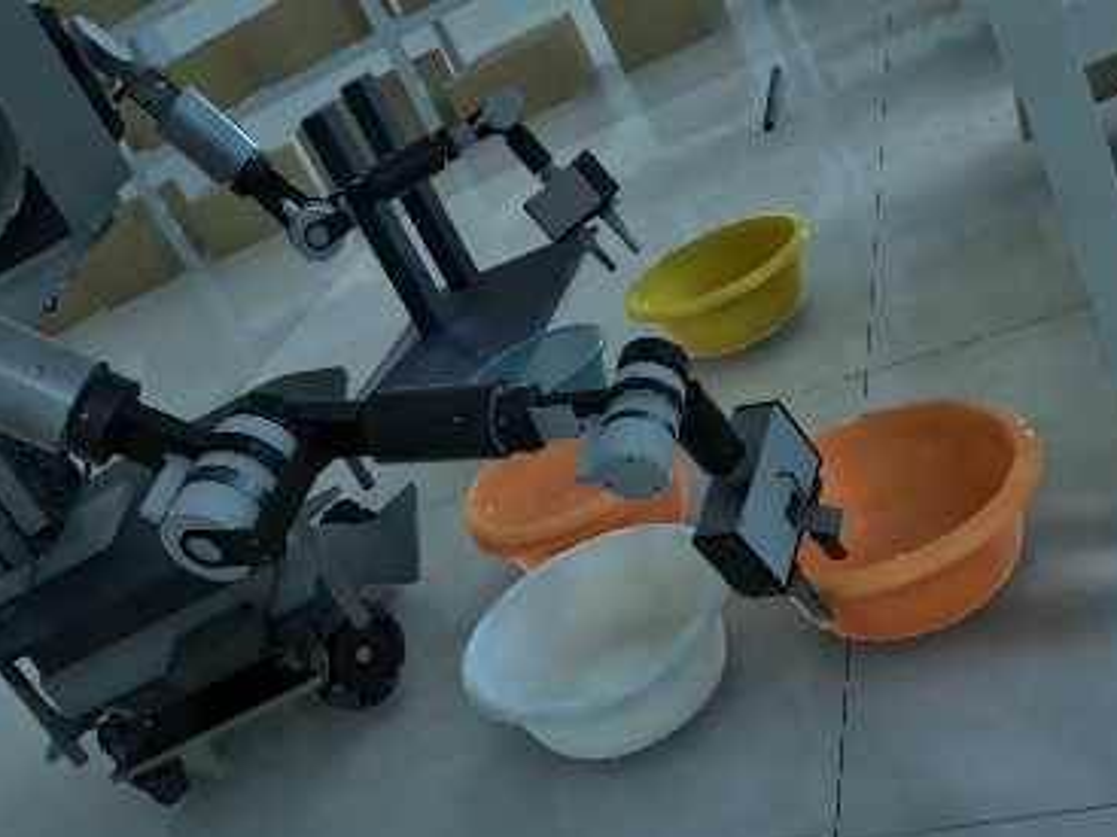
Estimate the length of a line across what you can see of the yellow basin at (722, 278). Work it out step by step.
Actual size ≈ 24.1 cm
Opposite edges: (653, 325), (800, 251)
Size in pixels = sqrt((800 - 653)^2 + (325 - 251)^2) = 165 px
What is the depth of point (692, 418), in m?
1.003
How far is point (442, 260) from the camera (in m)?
2.681
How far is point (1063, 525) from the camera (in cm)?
124.6
